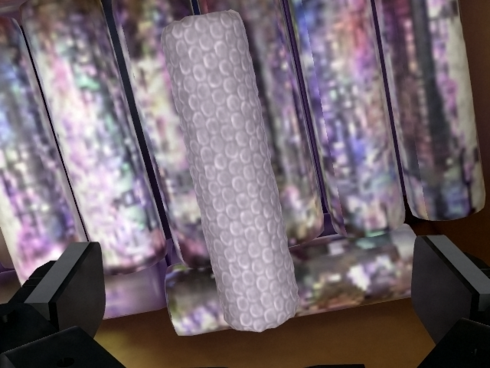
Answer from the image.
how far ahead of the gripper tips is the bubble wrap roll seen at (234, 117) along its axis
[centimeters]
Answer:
around 26.3 cm
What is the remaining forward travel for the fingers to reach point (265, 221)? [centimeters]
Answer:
around 25.8 cm
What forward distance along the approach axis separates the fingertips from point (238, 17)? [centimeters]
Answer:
around 29.0 cm
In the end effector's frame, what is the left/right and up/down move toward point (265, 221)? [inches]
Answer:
right: 0.6 in and down: 3.1 in
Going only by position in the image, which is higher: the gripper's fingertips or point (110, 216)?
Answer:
point (110, 216)
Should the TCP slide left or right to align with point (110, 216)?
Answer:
left
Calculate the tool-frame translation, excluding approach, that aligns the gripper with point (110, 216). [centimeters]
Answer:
left: 11.8 cm and down: 9.4 cm
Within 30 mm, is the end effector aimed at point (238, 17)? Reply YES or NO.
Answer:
NO
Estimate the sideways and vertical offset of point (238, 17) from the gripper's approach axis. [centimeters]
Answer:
left: 0.5 cm and up: 7.3 cm
